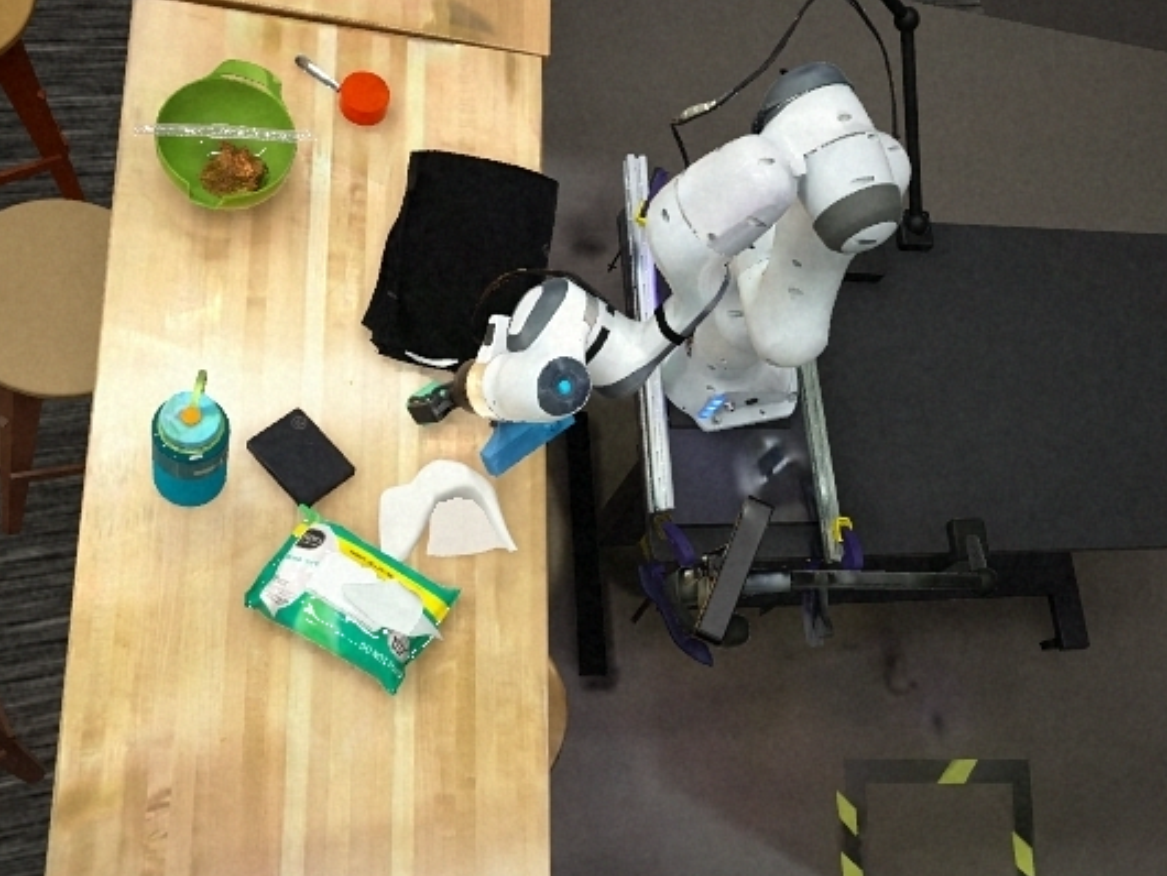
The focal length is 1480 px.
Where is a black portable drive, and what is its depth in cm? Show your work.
Location: (280, 445)
Edges: (270, 424), (330, 490)
Apparent span = sqrt((330 - 270)**2 + (490 - 424)**2) = 89 px
Actual span ~ 12.0 cm
Distance from the camera = focal length * actual span / apparent span = 1480 * 12.0 / 89 = 199.6 cm
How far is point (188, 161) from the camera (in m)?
2.08
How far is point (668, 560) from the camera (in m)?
2.18
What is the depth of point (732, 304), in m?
2.03
